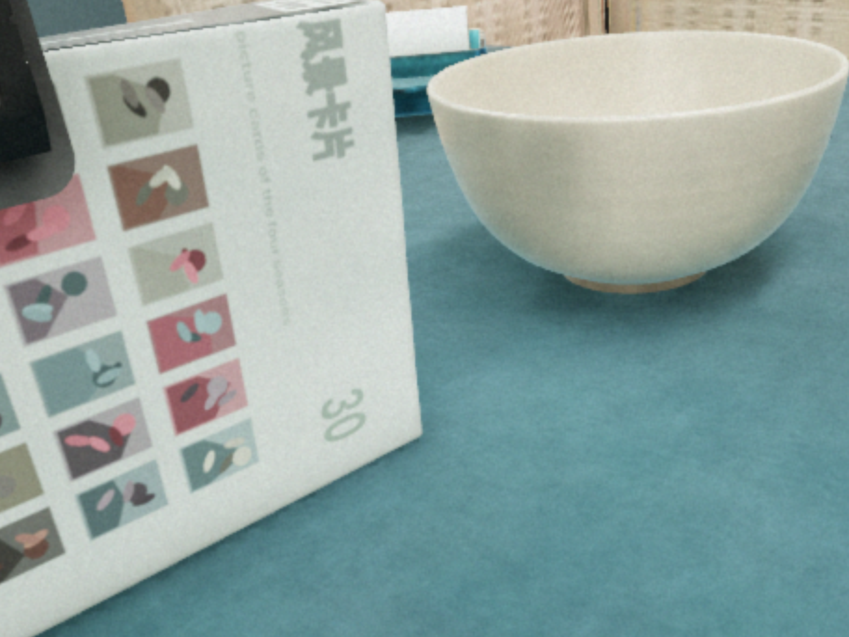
<question>is the beige bowl thinner than 6cm across
Write 1 for yes and 0 for no.</question>
<answer>0</answer>
<question>i need the depth for the beige bowl</question>
<answer>Approx. 22.7cm</answer>
